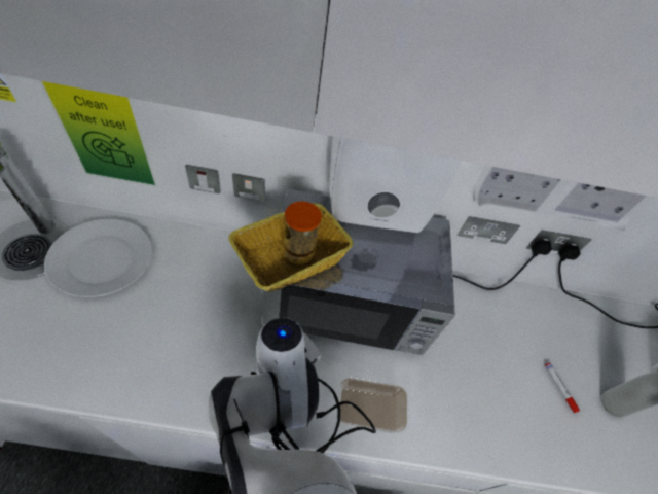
The camera's distance to the white plate seen at (86, 247) is greater than its distance to point (246, 481) by 0.67 meters.
From the look of it, the steel water bottle seen at (652, 395) is 0.94 meters from the camera.
In this image, the depth of point (429, 38) is roughly 0.46 meters.
Looking through the camera, point (418, 477) is about 1.06 meters away.
Point (27, 398) lies at roughly 0.91 meters from the camera.
The depth of point (578, 339) is 1.19 meters.
Seen from the camera, point (483, 217) lies at a depth of 1.08 meters.
Along the camera's viewing axis, point (309, 180) is 1.05 meters out.
